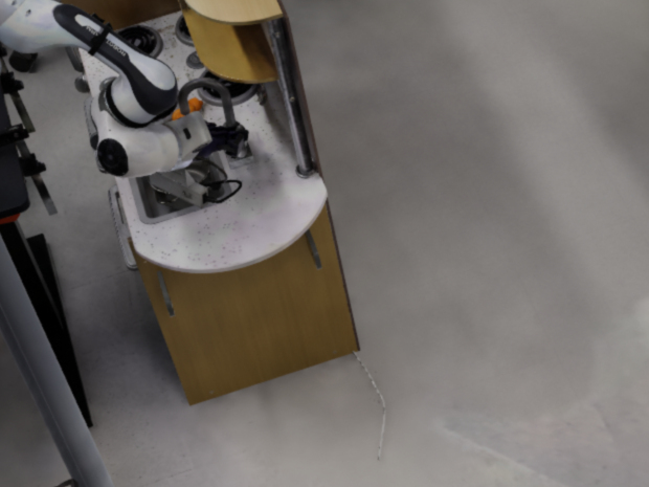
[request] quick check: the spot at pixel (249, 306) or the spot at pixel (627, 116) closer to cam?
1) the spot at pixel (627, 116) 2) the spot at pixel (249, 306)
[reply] 2)
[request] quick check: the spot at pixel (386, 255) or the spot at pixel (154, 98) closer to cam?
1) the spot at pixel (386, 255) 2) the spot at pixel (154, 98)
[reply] 2)
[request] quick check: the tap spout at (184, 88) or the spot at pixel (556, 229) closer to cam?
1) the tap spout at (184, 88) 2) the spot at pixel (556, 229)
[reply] 1)
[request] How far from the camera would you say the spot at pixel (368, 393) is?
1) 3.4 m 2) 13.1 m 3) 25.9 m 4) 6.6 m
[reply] 1)
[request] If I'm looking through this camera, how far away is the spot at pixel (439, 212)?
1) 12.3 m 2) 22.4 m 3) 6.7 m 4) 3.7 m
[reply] 4)
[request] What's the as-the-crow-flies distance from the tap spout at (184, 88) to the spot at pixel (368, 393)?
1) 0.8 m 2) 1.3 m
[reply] 1)
